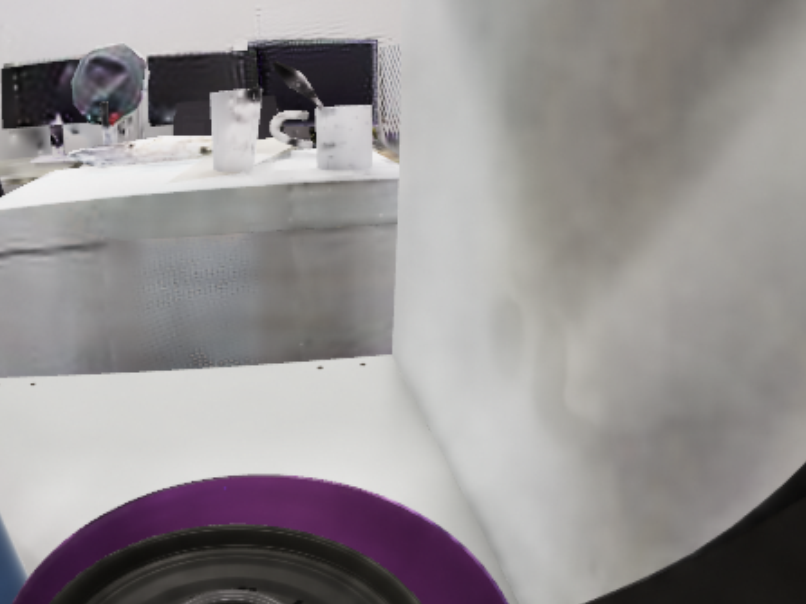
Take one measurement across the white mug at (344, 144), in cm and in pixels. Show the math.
Physical size ≈ 7.1 cm
Endpoints: (344, 107), (344, 169)
Size in pixels = 169 - 107 = 62 px
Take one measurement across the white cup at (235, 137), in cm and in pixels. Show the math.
Physical size ≈ 9.7 cm
Endpoints: (235, 90), (235, 171)
Size in pixels = 171 - 90 = 81 px
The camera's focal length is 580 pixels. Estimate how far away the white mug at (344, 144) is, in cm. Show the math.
Distance = focal length * physical size / size in pixels = 580 * 7.1 / 62 = 66.4 cm
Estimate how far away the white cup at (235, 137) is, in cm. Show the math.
Distance = focal length * physical size / size in pixels = 580 * 9.7 / 81 = 69.5 cm
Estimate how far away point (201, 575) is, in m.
0.077
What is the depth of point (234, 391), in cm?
39.9
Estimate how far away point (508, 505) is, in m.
0.241
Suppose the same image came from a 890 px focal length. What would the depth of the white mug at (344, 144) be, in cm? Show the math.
Distance = focal length * physical size / size in pixels = 890 * 7.1 / 62 = 101.9 cm
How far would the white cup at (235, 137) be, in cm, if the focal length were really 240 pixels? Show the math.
Distance = focal length * physical size / size in pixels = 240 * 9.7 / 81 = 28.7 cm
